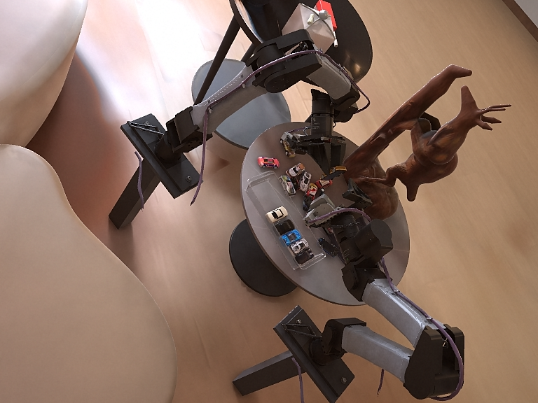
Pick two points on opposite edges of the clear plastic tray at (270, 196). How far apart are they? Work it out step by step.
Physical size: about 28.0 cm
Edges: (256, 175), (311, 265)
Size in pixels = sqrt((311 - 256)^2 + (265 - 175)^2) = 105 px
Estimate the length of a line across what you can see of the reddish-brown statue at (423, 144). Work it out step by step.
Physical size: about 23.2 cm
Edges: (393, 112), (451, 173)
Size in pixels = sqrt((451 - 393)^2 + (173 - 112)^2) = 84 px
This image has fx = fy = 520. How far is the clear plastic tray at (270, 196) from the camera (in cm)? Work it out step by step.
Distance from the camera = focal length * physical size / size in pixels = 520 * 28.0 / 105 = 138.7 cm
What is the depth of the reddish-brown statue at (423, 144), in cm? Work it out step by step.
Distance from the camera = focal length * physical size / size in pixels = 520 * 23.2 / 84 = 143.6 cm
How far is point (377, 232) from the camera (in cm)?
110.6
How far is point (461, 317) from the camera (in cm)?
218.8
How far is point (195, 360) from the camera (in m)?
1.527
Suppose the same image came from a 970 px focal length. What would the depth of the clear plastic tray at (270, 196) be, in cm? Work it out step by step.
Distance from the camera = focal length * physical size / size in pixels = 970 * 28.0 / 105 = 258.7 cm
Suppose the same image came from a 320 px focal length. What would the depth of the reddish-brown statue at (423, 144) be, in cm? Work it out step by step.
Distance from the camera = focal length * physical size / size in pixels = 320 * 23.2 / 84 = 88.4 cm
